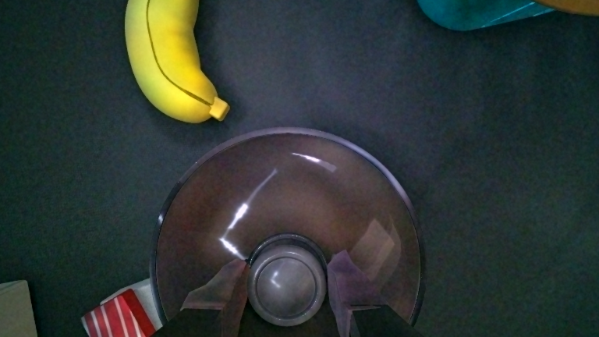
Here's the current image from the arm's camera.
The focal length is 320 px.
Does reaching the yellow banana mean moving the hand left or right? left
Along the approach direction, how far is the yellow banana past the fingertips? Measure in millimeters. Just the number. 85
